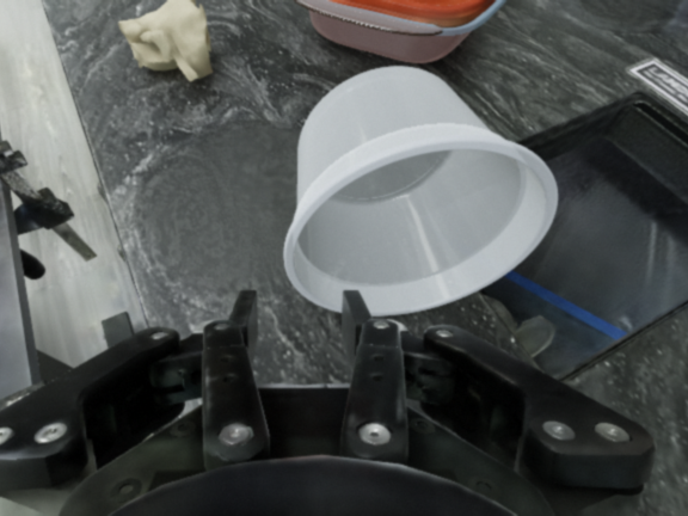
How far is the crumpled paper at (185, 47) located from the food container at (375, 34)?
A: 15.0 cm
B: 21.2 cm
C: 7.5 cm
D: 10.6 cm
A
How far is the surface at (174, 147) located from the translucent plastic tub at (430, 184)?
A: 58.1 cm
B: 39.1 cm
C: 26.3 cm
D: 17.7 cm
D
How far is the surface at (625, 395) located from the surface at (103, 178)?
A: 33.1 cm
B: 16.4 cm
C: 23.3 cm
A
How far is the surface at (657, 411) located from the surface at (25, 454)?
A: 26.6 cm
B: 55.9 cm
A
How far is the surface at (271, 343) located from the surface at (226, 442)?
A: 4.8 cm
B: 8.3 cm
C: 2.8 cm
D: 14.2 cm
D
the depth at the food container at (375, 34)?
A: 22.3 cm
B: 31.6 cm
B
